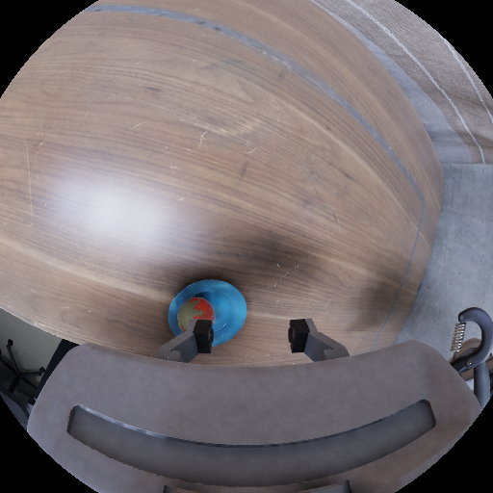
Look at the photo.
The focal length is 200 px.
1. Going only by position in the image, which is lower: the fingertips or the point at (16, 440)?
the point at (16, 440)
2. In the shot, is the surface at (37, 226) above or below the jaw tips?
above
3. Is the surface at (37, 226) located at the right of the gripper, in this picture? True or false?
false
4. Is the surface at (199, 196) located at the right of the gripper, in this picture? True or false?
false
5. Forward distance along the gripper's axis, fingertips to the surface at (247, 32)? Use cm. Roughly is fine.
approx. 13 centimetres
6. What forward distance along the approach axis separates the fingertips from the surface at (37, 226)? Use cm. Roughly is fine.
approx. 3 centimetres
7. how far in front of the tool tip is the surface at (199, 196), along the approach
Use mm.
approx. 102 millimetres
